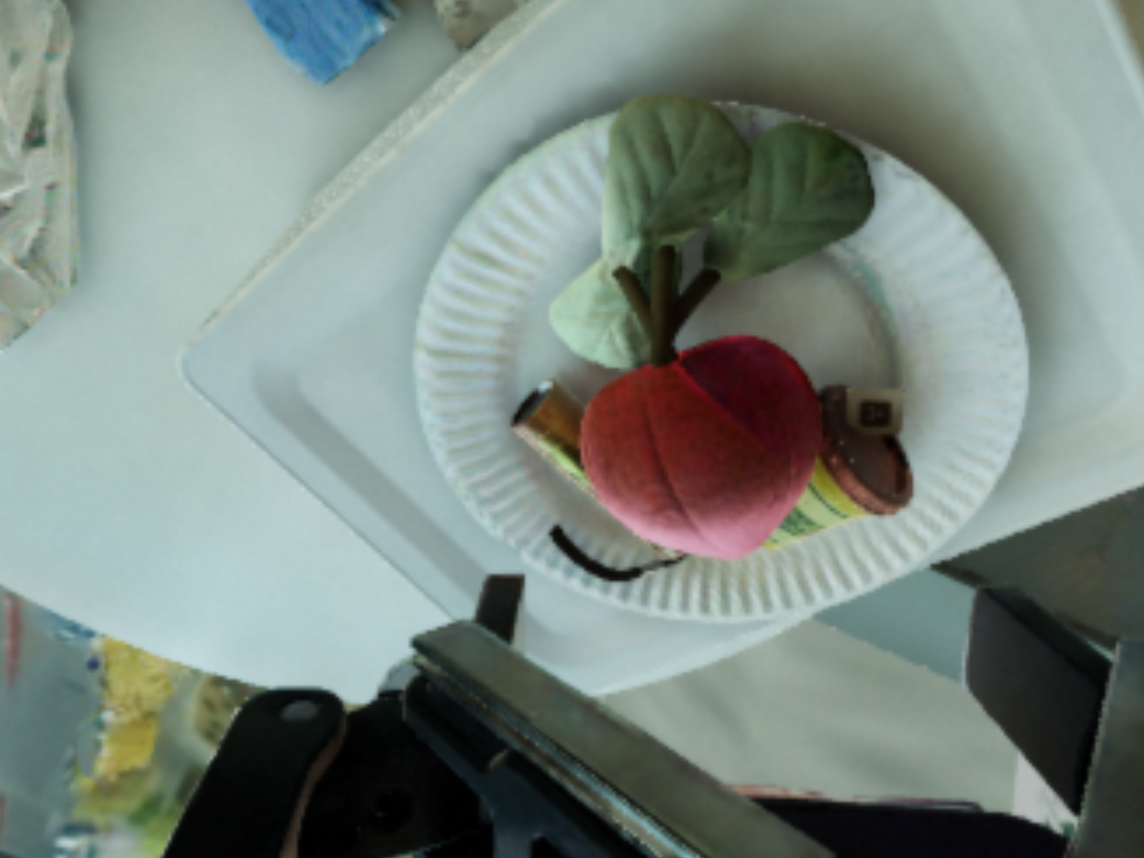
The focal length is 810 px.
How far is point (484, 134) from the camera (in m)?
0.270
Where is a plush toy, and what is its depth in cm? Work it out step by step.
Position in the image: (729, 450)
Opposite edges: (648, 539), (739, 133)
Size in the image = √((739 - 648)² + (539 - 133)²) = 416 px
Physical size ≈ 12.5 cm
Distance from the camera = focal length × physical size / size in the image = 810 × 12.5 / 416 = 24.3 cm
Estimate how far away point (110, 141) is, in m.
0.465
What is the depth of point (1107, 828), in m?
0.072
